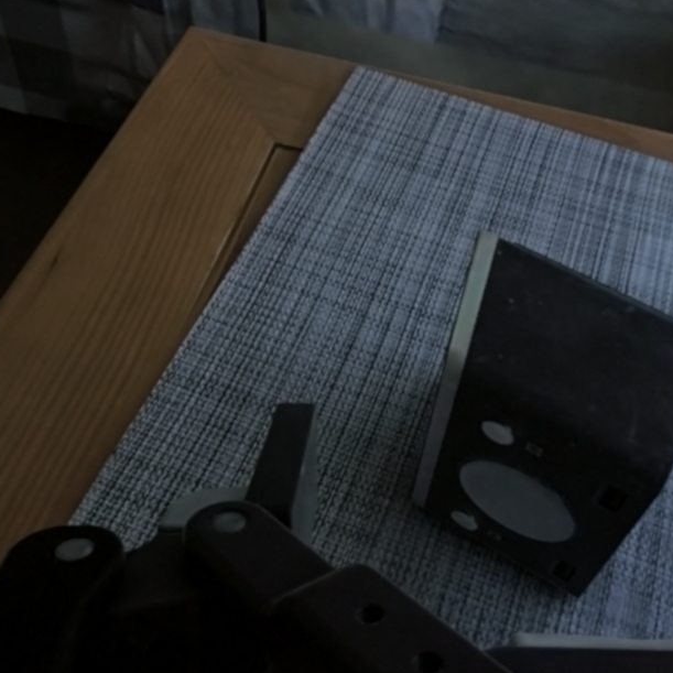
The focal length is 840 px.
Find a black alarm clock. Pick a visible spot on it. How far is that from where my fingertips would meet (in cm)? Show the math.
Where the fingertips would meet: pixel (535, 426), depth: about 16.9 cm
Black alarm clock: pixel (524, 398), depth: about 24.0 cm
Forward = object depth - fingertip depth = 24.0 - 16.9 = 7.1 cm
Right of the fingertips: about 0.9 cm
Down from the fingertips: about 0.9 cm
Distance = sqrt(forward^2 + right^2 + down^2) = sqrt(7.1^2 + 0.9^2 + 0.9^2) = 7.2 cm
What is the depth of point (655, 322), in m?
0.26
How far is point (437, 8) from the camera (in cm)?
84.0
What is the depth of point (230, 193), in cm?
41.4
